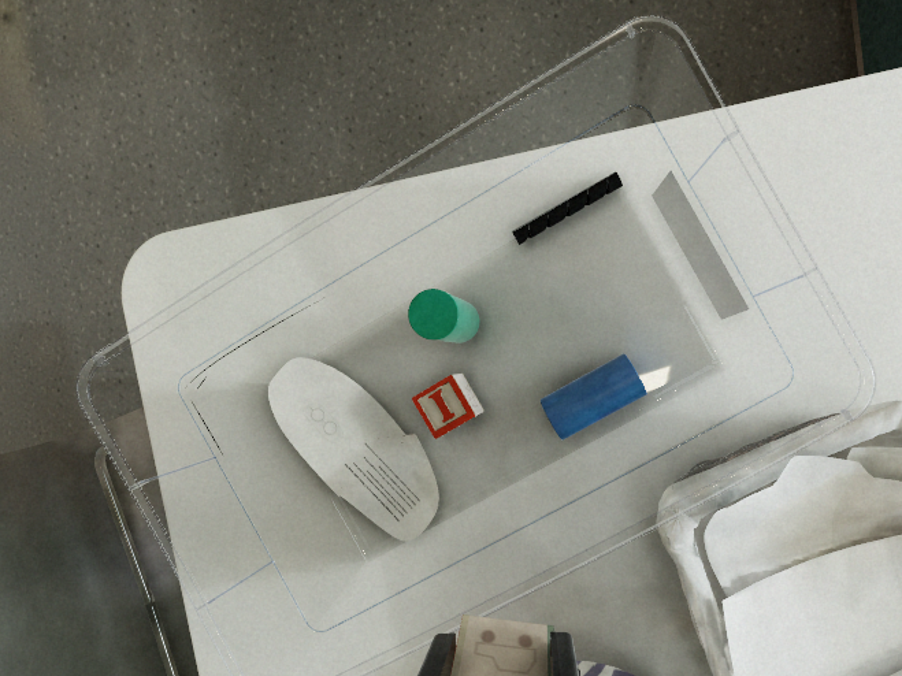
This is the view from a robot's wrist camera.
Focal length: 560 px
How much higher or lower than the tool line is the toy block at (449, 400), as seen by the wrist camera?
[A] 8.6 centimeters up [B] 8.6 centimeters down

A

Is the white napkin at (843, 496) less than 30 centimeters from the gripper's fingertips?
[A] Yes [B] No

A

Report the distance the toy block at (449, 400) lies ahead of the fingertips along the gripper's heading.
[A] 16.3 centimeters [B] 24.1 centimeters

A

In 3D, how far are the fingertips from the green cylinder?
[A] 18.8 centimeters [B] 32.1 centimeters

A

